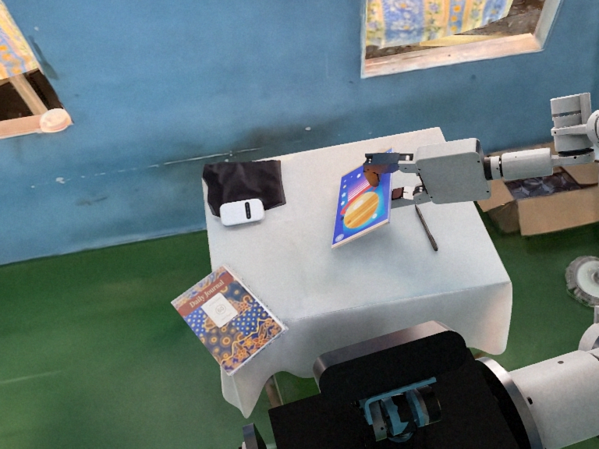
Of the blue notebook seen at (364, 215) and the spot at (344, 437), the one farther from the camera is the blue notebook seen at (364, 215).
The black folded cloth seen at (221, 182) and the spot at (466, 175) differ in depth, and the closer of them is the spot at (466, 175).
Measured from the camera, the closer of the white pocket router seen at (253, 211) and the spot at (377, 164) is the spot at (377, 164).
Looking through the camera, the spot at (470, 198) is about 1.126m away.
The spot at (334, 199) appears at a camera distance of 1.315m.
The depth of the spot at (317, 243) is 1.243m.
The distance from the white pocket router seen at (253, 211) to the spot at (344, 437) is 0.728m.
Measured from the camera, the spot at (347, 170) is 1.368m away.
